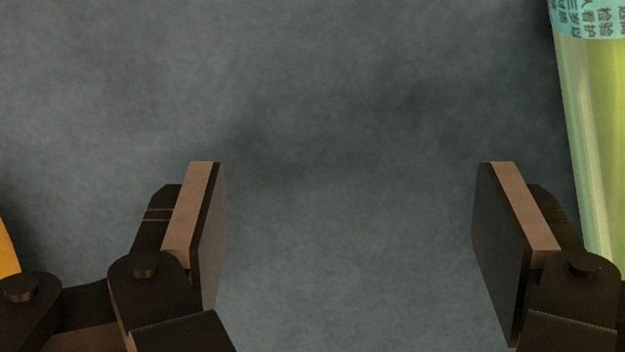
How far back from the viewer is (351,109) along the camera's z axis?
0.18m

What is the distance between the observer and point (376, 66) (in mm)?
175

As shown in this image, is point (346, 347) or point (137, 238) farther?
point (346, 347)

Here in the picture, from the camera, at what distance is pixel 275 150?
18.6cm

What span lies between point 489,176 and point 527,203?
0.040 feet

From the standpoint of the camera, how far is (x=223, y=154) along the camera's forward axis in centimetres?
18.7

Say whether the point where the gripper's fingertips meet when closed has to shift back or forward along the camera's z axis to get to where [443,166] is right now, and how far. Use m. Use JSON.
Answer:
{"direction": "forward", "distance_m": 0.021}

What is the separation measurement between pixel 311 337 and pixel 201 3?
0.10 m

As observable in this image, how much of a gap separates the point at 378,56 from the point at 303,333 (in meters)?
0.08

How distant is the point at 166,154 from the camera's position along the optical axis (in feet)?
0.61

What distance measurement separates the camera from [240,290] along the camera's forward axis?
20.7cm

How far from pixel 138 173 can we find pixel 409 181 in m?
0.07

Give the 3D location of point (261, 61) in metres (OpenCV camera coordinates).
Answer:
(-0.012, -0.027, 0.175)

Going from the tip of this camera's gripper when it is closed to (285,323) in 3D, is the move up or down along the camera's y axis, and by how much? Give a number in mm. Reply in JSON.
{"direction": "down", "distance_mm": 35}

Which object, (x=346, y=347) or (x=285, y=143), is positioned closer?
(x=285, y=143)

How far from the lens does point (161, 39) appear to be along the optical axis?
0.17 m

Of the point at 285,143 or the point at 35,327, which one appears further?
the point at 285,143

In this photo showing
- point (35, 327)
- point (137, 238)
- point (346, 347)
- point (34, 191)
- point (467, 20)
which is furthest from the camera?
point (346, 347)

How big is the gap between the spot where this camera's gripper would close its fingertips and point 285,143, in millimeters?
28

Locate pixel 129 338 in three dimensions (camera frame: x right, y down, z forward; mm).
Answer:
(-26, 23, 107)

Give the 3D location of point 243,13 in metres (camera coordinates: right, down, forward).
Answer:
(-0.016, -0.037, 0.169)

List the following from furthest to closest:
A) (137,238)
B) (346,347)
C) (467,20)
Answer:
(346,347) > (467,20) > (137,238)

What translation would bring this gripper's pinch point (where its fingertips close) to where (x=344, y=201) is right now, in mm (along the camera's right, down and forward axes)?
(0, 0, 26)

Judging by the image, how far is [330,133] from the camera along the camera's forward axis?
0.18 m

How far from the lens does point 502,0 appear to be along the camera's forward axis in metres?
0.17

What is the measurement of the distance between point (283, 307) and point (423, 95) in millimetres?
72
